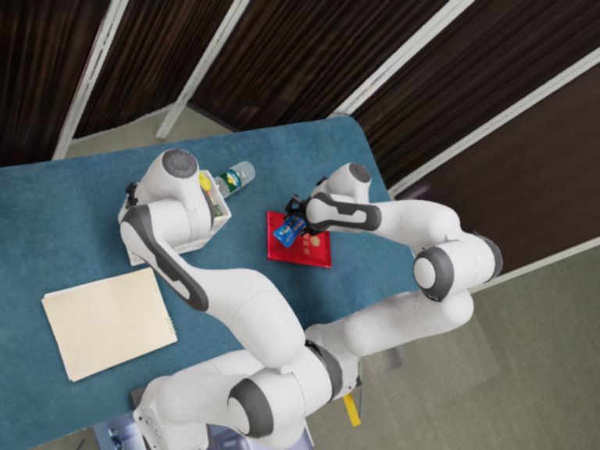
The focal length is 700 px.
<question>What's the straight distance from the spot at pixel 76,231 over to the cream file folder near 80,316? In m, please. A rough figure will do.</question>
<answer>0.2</answer>
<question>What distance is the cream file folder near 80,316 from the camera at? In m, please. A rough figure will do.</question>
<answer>1.8</answer>
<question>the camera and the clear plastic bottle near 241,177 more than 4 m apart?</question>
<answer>No</answer>
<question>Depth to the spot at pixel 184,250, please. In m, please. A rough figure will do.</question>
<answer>2.0</answer>
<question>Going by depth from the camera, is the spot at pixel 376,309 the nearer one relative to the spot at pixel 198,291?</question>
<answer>No</answer>
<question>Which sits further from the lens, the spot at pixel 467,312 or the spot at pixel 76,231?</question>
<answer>spot at pixel 76,231</answer>
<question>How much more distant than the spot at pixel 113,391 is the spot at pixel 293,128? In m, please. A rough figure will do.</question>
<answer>0.6</answer>
